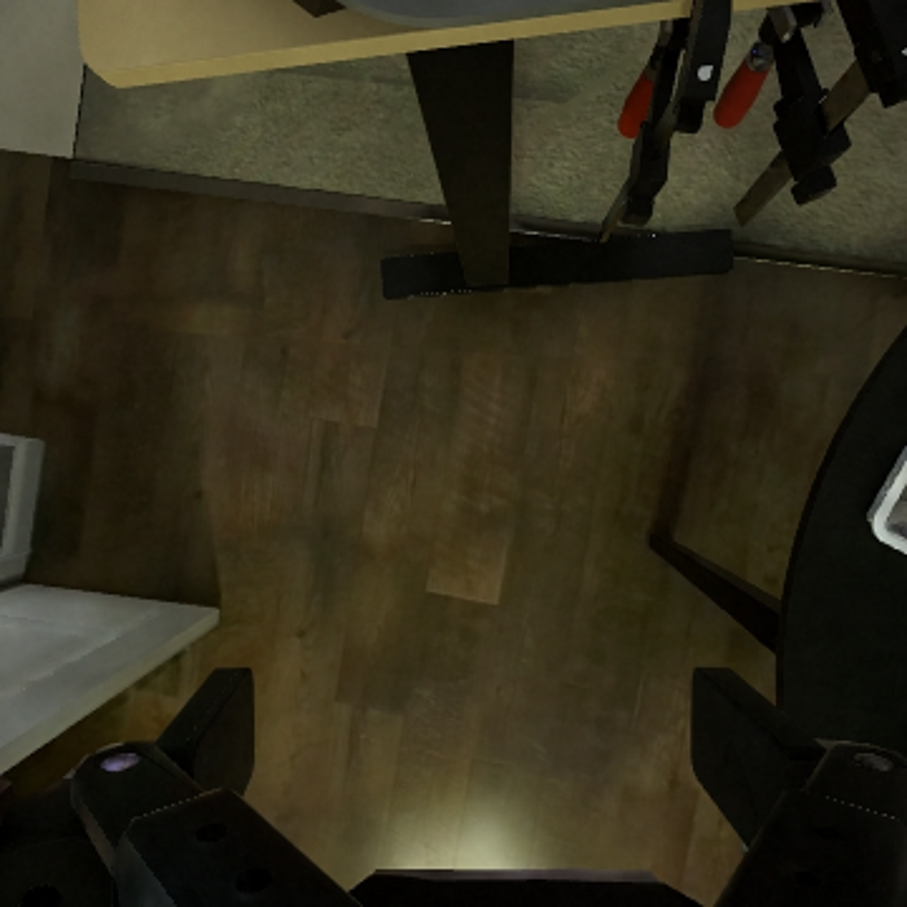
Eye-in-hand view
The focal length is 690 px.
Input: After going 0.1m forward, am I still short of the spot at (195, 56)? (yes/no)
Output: yes
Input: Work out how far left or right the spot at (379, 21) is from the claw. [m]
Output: left by 0.035m
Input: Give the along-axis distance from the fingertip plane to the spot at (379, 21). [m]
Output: roughly 0.268m
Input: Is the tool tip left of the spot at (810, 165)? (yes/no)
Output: yes
